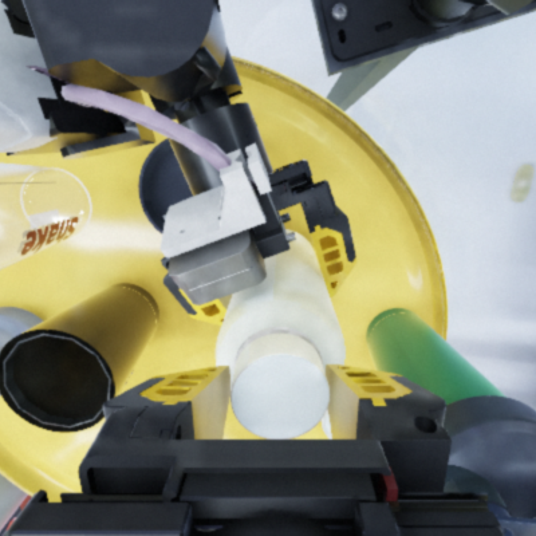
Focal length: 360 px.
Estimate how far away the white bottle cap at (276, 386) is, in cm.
15.4
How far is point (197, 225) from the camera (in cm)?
17.2
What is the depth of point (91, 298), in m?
0.33
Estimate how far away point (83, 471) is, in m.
0.08
